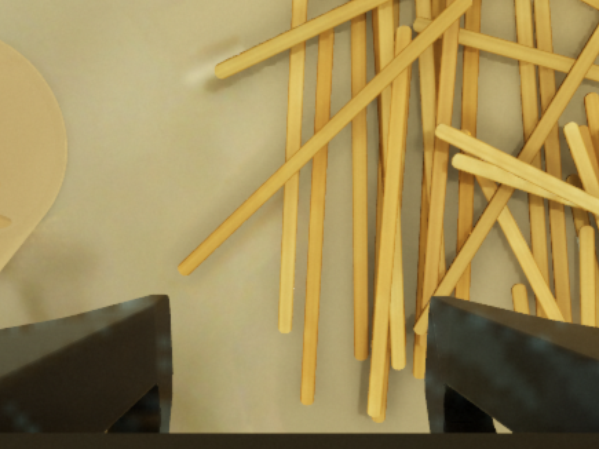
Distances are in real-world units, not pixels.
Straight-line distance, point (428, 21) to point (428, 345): 8.0 inches.
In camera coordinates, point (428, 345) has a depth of 5.3 inches.
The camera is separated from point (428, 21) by 12.6 inches.
